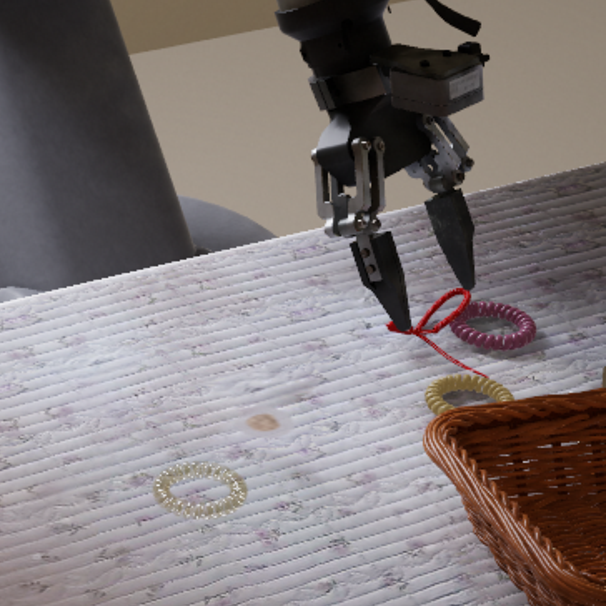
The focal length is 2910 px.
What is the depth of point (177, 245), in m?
2.320
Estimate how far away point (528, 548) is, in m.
1.501
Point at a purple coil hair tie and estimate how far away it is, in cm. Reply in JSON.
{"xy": [525, 335], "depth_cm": 182.1}
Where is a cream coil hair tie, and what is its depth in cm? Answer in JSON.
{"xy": [496, 390], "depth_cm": 175.9}
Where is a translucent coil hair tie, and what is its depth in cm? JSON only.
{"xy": [233, 498], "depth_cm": 163.6}
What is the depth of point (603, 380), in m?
1.768
